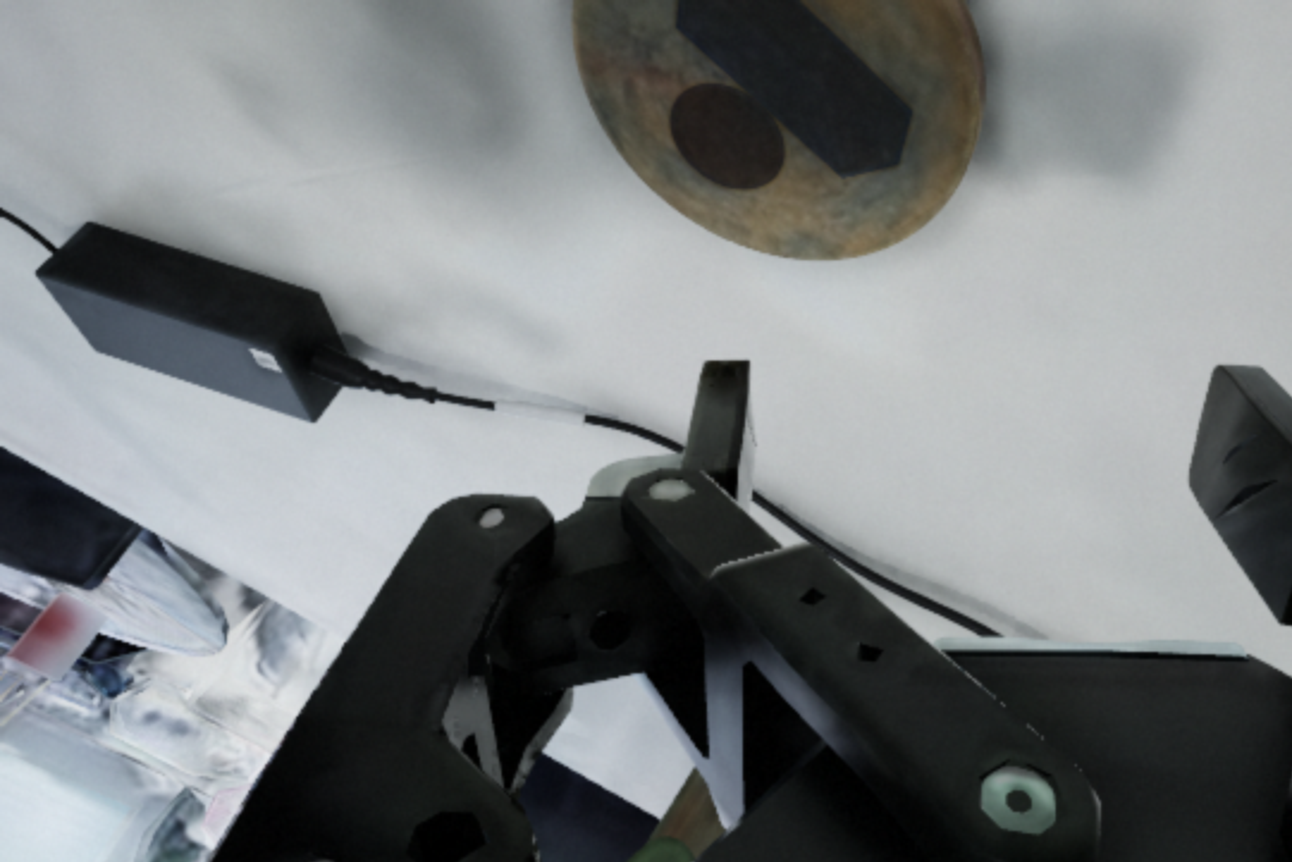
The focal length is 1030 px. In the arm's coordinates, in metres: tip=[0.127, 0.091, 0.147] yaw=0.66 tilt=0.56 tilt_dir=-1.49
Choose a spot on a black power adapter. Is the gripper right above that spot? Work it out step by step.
Black power adapter: at (139, 325)
Where the gripper would land: (1073, 66)
Gap right in the picture ~ -0.316 m
Gap up in the picture ~ -0.164 m
Picture right, in the arm's axes = (cos(yaw), sin(yaw)) = (cos(0.66), sin(0.66)) = (0.790, 0.613)
Picture up, in the arm's axes = (-sin(yaw), cos(yaw)) = (-0.613, 0.790)
Move = gap right * picture right + gap up * picture up = -0.316 * (0.790, 0.613) + (-0.164) * (-0.613, 0.790) = (-0.149, -0.323) m
New position = tip + move = (0.127, 0.091) + (-0.149, -0.323) = (-0.022, -0.232) m
Length of the move = sqrt((-0.149)**2 + (-0.323)**2) = 0.356 m
Lined up (within 0.02 m)? 0.356 >= 0.02, so no
